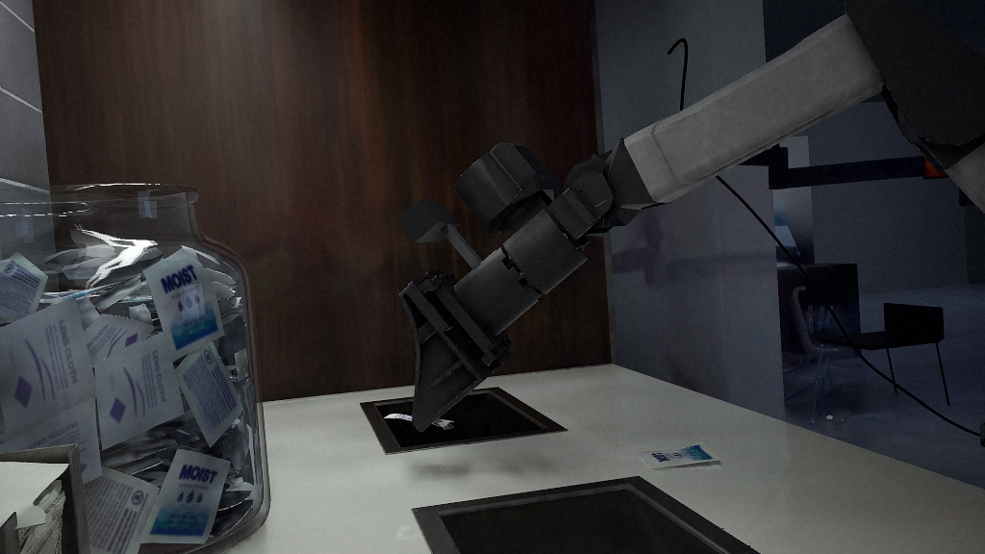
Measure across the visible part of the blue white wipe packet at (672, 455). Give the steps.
Actual size: about 5.9 cm
Edges: (643, 459), (710, 450)
Apparent size = sqrt((710 - 643)^2 + (459 - 450)^2) = 68 px
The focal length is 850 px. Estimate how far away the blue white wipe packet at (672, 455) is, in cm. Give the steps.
Depth = focal length * actual size / apparent size = 850 * 5.9 / 68 = 73.8 cm
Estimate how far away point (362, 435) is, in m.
0.92
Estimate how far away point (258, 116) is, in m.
1.15
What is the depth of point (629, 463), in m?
0.73
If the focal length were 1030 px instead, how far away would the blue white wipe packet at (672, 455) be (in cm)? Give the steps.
Depth = focal length * actual size / apparent size = 1030 * 5.9 / 68 = 89.4 cm
